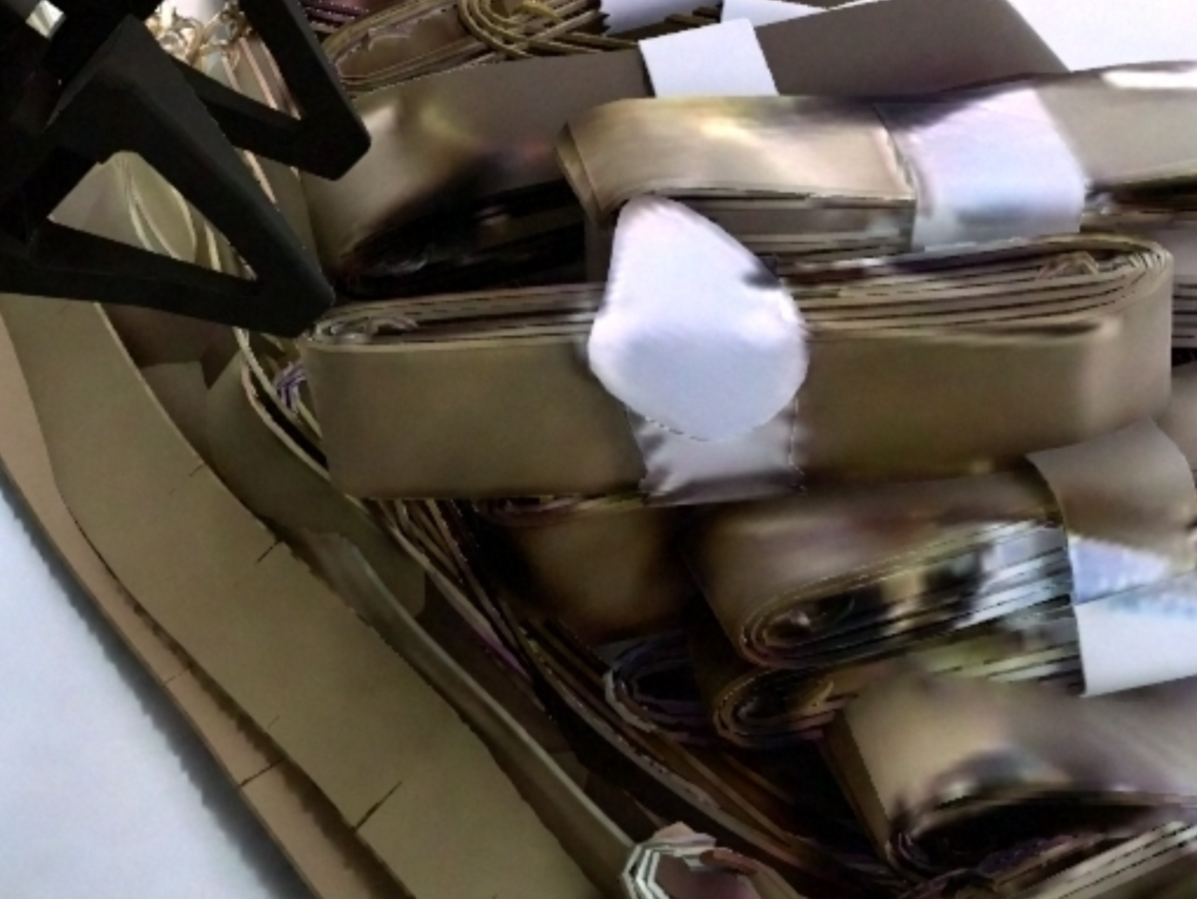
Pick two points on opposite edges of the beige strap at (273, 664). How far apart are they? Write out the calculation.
Real size ~ 3.8 cm
Edges: (232, 701), (347, 601)
Apparent size = sqrt((347 - 232)**2 + (701 - 601)**2) = 152 px
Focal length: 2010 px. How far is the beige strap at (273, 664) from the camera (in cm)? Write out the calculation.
Distance from the camera = focal length * real size / apparent size = 2010 * 3.8 / 152 = 50.2 cm
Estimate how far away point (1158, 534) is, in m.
0.44
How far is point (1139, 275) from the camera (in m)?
0.45
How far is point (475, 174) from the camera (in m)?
0.51
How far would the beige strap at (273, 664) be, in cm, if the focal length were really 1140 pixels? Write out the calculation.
Distance from the camera = focal length * real size / apparent size = 1140 * 3.8 / 152 = 28.5 cm
